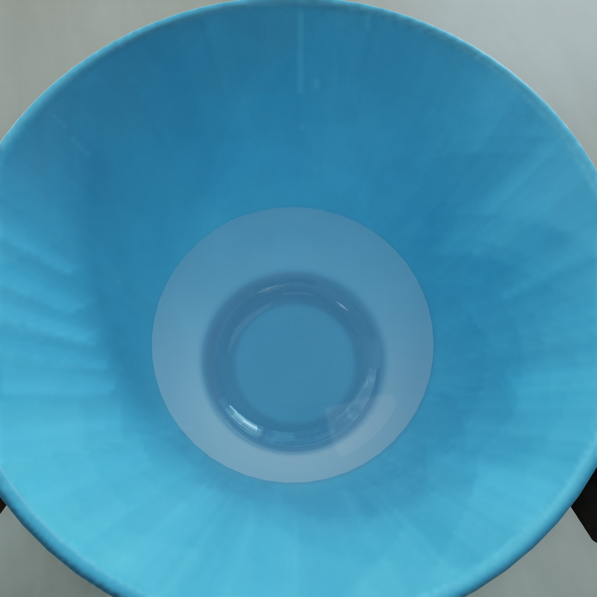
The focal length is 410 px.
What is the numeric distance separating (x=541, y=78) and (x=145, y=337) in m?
0.176

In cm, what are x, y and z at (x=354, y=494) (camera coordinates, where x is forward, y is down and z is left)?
(6.5, 3.1, -0.9)

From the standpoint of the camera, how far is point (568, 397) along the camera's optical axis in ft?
0.150

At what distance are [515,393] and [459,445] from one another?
0.036ft

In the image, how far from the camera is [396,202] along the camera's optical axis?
0.083 meters

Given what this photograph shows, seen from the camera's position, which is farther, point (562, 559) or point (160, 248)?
point (562, 559)

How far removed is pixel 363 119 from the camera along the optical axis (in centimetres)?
7.2

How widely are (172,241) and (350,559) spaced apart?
66 millimetres

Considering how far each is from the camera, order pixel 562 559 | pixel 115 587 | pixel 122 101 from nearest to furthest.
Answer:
1. pixel 115 587
2. pixel 122 101
3. pixel 562 559

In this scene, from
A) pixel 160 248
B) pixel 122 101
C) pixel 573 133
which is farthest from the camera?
pixel 573 133

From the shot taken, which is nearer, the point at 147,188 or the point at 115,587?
the point at 115,587

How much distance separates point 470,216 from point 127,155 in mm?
57

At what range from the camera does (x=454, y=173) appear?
6.8cm

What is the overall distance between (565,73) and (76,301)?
0.194 metres

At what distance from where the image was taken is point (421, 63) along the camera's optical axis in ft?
0.196

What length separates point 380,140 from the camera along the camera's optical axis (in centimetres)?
7.4

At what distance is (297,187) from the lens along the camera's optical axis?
3.56 inches

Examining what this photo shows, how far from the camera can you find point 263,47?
0.062 metres

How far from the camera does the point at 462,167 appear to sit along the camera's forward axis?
0.066m

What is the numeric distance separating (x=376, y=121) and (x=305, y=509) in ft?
0.211

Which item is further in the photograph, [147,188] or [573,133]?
[573,133]

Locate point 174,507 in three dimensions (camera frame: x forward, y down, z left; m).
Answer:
(0.053, 0.027, 0.016)

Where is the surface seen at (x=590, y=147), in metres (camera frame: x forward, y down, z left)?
(0.152, -0.056, -0.108)
